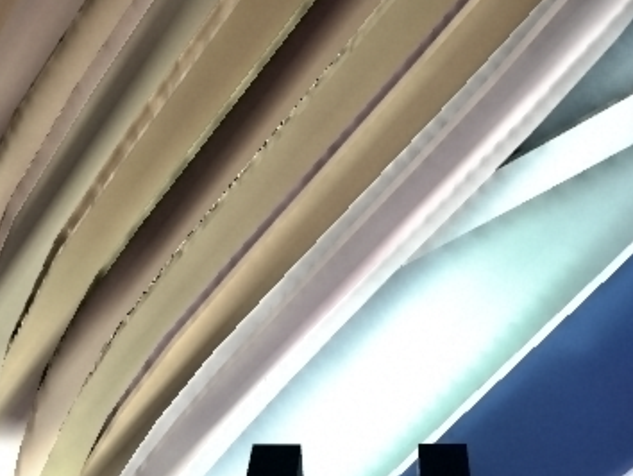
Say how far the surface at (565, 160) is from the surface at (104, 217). It comes to 3.4 inches.
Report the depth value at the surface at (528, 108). That's 5.8 inches.
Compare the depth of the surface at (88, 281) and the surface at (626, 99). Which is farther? That would be the surface at (88, 281).
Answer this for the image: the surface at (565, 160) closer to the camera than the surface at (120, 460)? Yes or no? Yes.
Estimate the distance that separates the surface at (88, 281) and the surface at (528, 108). I'd say 3.6 inches.
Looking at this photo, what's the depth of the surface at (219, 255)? The surface at (219, 255) sits about 6.8 inches away.
